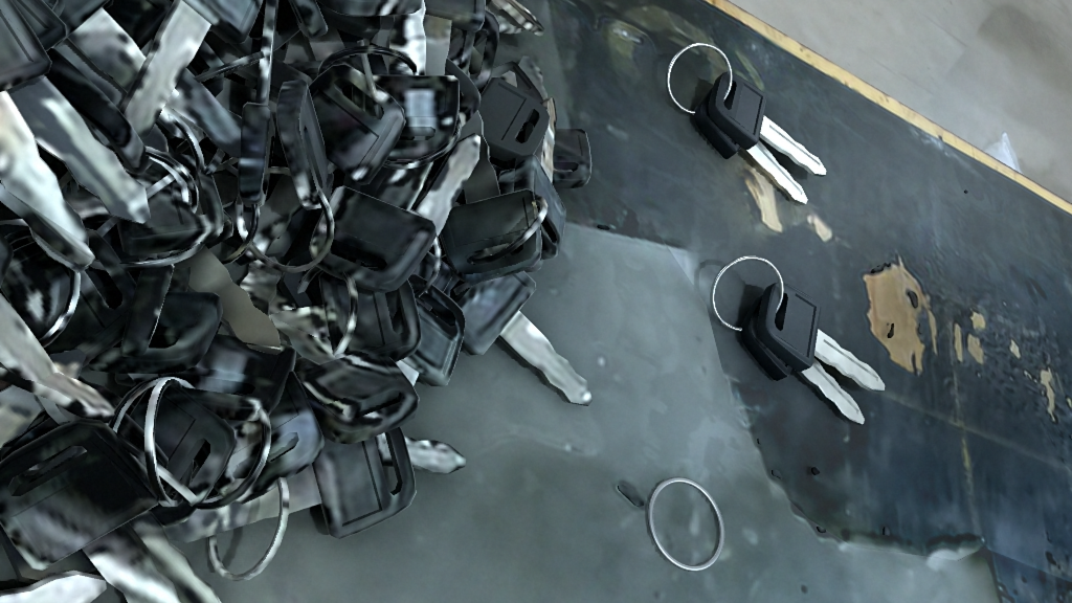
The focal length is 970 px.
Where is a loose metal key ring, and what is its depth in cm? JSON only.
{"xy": [694, 567], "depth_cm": 26.0}
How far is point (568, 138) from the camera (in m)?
0.29
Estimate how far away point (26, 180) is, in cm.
16.7
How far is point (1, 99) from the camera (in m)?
0.16
